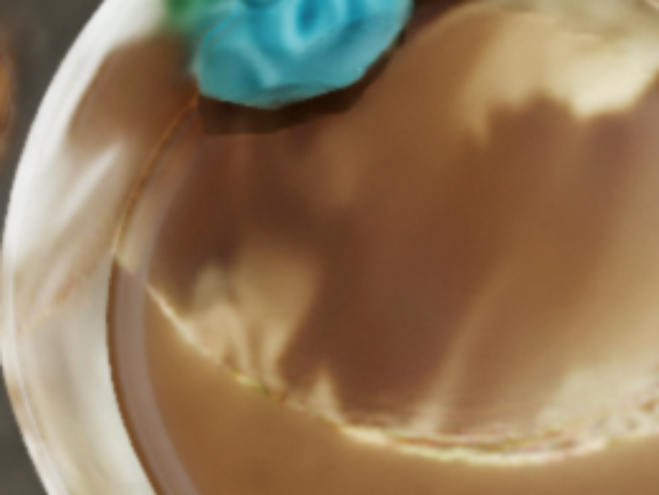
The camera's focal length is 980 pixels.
If I'm looking through this camera, how far away is the turquoise decoration at pixel [304, 51]?
Answer:
8.5 inches
For this image, determine the depth of the round container at pixel [541, 263].
Answer:
8.1 inches
how far away is the point at [99, 420] from the camera in this shot
Answer:
8.1 inches
